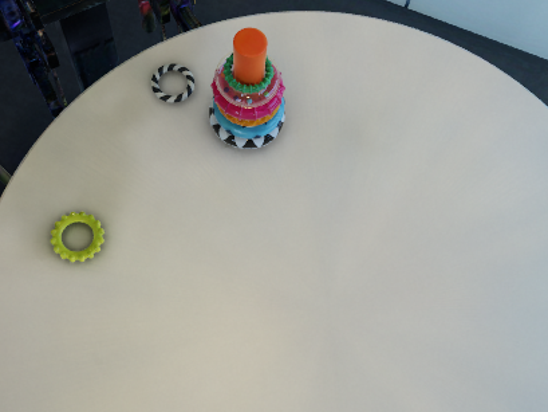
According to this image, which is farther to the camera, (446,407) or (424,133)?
(424,133)

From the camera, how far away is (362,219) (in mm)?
1081

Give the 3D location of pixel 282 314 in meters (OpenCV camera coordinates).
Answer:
(0.011, 0.142, 1.029)

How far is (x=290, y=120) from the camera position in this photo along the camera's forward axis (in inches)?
44.39

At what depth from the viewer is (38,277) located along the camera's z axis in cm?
102.8

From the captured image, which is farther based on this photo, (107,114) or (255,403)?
(107,114)

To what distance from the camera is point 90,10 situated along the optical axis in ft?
4.426

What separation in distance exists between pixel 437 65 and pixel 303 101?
0.212 metres

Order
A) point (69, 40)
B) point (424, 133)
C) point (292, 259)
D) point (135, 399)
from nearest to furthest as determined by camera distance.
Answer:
1. point (135, 399)
2. point (292, 259)
3. point (424, 133)
4. point (69, 40)

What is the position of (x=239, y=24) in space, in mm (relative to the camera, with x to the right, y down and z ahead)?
(-51, -266, 1177)

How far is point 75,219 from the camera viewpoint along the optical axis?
1.047 m

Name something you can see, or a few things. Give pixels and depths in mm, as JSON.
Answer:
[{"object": "orange rod", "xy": [253, 50], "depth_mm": 941}, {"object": "blue ring", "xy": [240, 129], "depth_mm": 1062}, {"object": "yellow green ring", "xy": [95, 223], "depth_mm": 1044}, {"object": "clear ring", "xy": [239, 97], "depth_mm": 999}]

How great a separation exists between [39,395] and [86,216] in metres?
0.233

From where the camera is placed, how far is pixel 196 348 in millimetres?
1007

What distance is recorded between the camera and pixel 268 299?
103.4 cm

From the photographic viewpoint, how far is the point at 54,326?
100.7 cm

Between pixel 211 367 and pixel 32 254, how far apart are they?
27.4 cm

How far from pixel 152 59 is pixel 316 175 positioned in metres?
0.290
